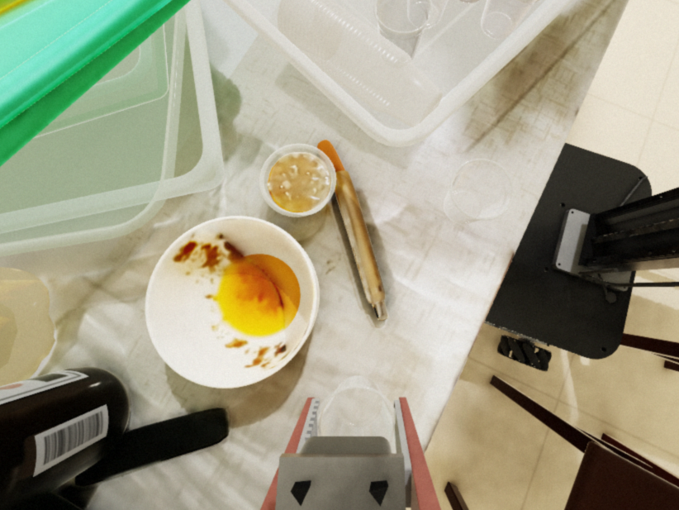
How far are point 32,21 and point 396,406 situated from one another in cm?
28.0

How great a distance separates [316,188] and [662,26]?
1906mm

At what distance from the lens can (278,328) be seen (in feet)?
0.672

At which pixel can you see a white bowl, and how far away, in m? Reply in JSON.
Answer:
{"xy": [213, 273], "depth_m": 0.212}

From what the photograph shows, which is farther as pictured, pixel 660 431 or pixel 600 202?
pixel 660 431

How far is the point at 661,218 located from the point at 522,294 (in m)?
0.306

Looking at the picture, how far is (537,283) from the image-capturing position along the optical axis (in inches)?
25.50

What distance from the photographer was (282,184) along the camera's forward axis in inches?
8.08

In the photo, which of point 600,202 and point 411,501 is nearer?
point 411,501

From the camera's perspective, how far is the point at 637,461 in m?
0.654

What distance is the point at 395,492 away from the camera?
5.6 cm

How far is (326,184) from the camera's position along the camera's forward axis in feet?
0.661

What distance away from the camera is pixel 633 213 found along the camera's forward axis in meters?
0.515

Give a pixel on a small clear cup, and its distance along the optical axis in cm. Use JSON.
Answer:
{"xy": [303, 189], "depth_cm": 20.3}

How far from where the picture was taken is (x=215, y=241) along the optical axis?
19.8 centimetres

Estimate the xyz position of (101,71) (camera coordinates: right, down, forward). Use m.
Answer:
(-0.137, -0.108, 0.170)

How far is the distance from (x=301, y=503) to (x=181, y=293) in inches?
6.86

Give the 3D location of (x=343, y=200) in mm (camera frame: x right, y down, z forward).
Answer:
(5, -44, 207)

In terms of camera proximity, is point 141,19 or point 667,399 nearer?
point 141,19
